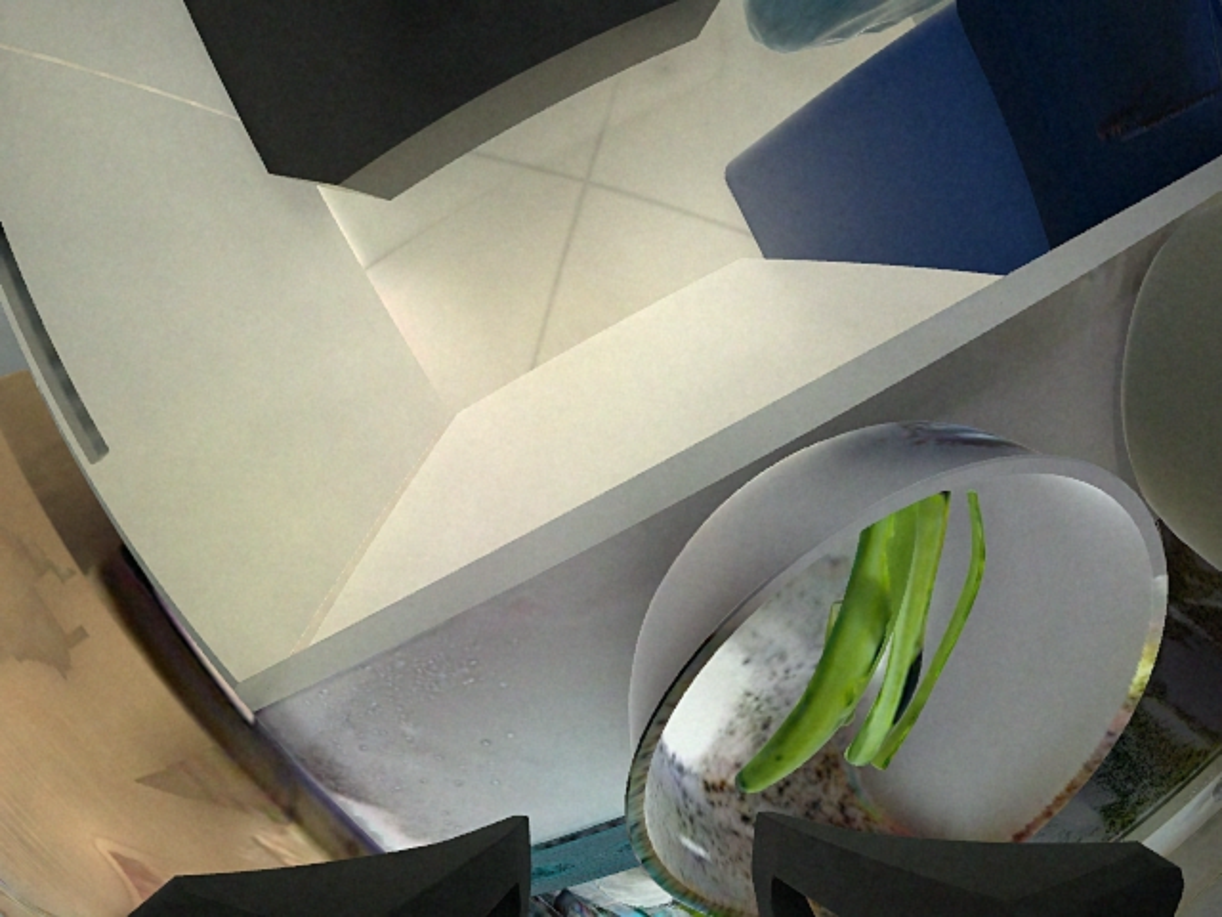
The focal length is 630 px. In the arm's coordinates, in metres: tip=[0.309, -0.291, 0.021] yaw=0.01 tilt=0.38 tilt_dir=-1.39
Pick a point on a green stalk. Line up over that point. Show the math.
Green stalk: pixel (888, 551)
Where the gripper would land: (632, 774)
Error right in the picture ~ 0.065 m
Error up in the picture ~ 0.033 m
Picture right, in the arm's axes = (cos(yaw), sin(yaw)) = (cos(0.01), sin(0.01)) = (1.000, 0.010)
Picture up, in the arm's axes = (-sin(yaw), cos(yaw)) = (-0.010, 1.000)
Move = error right * picture right + error up * picture up = 0.065 * (1.000, 0.010) + 0.033 * (-0.010, 1.000) = (0.065, 0.034) m
New position = tip + move = (0.309, -0.291) + (0.065, 0.034) = (0.374, -0.257) m
Distance to move = sqrt(0.065**2 + 0.034**2) = 0.073 m
Already lined up (within 0.02 m)? 0.073 >= 0.02, so no
